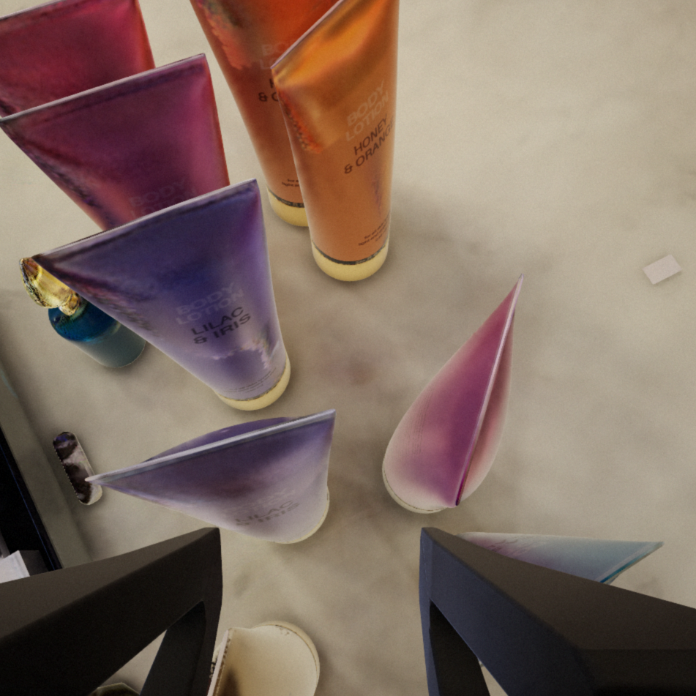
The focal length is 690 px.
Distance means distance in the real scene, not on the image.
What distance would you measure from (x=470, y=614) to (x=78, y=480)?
1.143 feet

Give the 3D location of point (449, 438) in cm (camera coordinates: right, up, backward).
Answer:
(3.2, -2.8, -21.4)

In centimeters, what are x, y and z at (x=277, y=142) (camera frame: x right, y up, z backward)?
(-3.6, 10.5, -35.2)

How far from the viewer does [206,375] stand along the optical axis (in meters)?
0.323

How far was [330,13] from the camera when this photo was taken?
244 mm

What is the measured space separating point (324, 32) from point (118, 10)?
78mm

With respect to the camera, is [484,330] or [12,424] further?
[12,424]

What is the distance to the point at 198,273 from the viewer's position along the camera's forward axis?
24.6 centimetres

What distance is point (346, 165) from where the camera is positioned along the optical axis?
0.306 metres

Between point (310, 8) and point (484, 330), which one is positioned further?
point (310, 8)

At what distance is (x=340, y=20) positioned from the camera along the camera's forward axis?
251 mm

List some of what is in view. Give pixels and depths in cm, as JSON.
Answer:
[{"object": "mottled hair clip", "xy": [71, 465], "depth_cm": 38.6}, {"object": "orange lotion tube", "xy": [333, 61], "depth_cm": 25.7}, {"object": "purple lotion tube", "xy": [223, 470], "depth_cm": 20.9}, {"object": "pink lotion tube", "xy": [426, 476], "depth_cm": 23.3}]

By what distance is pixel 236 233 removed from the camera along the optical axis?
9.46 inches

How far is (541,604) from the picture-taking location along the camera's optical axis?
6.2 centimetres

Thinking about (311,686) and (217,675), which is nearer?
(217,675)

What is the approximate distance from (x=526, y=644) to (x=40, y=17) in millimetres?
269

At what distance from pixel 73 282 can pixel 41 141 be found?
0.174 feet

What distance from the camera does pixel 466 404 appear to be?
0.212 metres
